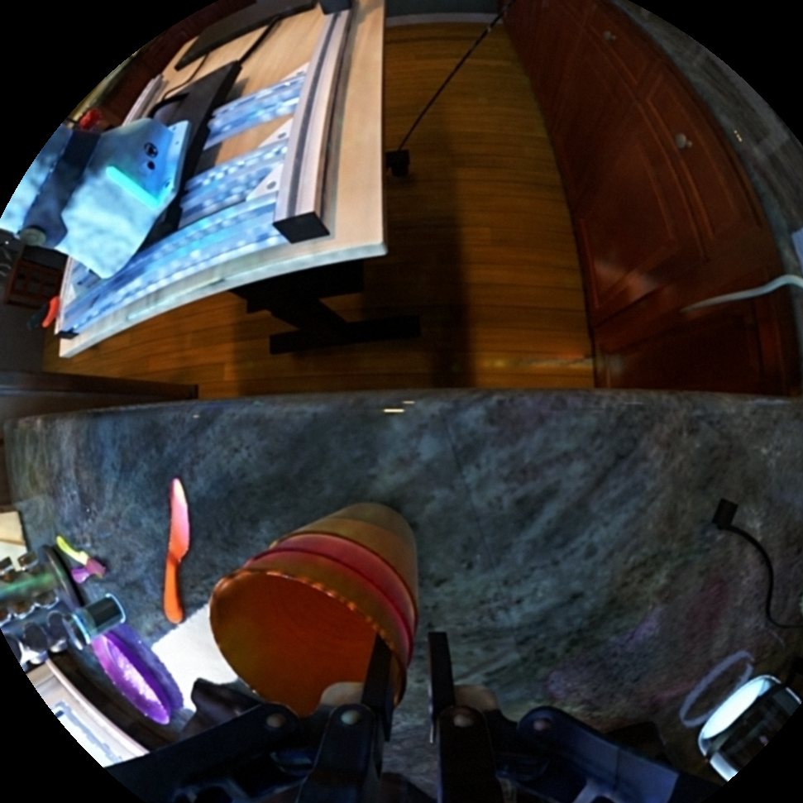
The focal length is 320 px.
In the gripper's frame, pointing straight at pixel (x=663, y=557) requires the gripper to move down.
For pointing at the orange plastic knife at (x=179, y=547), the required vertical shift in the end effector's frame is down.
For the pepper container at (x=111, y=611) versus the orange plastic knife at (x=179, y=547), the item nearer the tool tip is the orange plastic knife.
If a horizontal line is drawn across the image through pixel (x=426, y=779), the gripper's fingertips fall above it.
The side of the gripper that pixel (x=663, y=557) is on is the right.
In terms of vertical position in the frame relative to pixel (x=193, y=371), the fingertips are further down.
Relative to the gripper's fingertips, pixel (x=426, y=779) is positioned 7 millimetres right, 341 millimetres down and 106 millimetres forward.
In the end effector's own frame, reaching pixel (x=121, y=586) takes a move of 372 millimetres left, 125 millimetres down and 139 millimetres forward.
